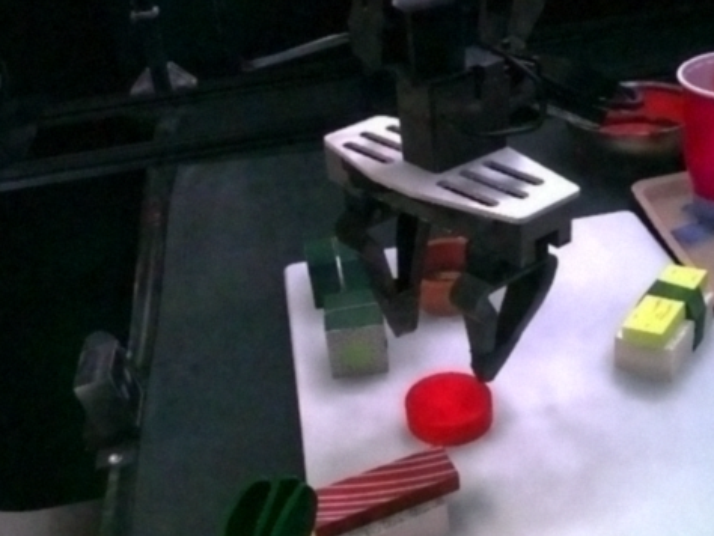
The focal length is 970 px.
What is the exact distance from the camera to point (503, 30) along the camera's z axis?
679 millimetres

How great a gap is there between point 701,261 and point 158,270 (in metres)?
0.418

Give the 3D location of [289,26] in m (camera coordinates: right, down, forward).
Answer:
(-0.076, -0.276, 1.128)

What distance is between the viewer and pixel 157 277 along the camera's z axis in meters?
0.777

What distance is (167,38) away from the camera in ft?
3.687

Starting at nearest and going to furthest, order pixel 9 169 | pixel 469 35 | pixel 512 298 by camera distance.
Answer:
pixel 469 35 → pixel 512 298 → pixel 9 169

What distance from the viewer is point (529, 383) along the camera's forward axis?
1.920 ft

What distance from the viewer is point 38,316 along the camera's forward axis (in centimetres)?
131.6

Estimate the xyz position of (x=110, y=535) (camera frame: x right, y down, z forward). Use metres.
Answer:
(-0.135, 0.146, 0.528)

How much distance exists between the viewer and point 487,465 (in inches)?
20.71

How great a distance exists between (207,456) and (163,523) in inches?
2.18

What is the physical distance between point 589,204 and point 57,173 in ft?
1.710

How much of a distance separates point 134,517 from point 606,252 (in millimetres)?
383

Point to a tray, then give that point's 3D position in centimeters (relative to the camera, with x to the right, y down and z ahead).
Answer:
(711, 255), at (25.6, -0.9, 69.3)

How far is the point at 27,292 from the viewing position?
129.8cm

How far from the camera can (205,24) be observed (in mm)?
1108

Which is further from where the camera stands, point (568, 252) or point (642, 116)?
point (642, 116)

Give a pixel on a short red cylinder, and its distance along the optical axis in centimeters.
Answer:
(455, 411), 54.2 centimeters

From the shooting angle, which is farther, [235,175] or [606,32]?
[606,32]
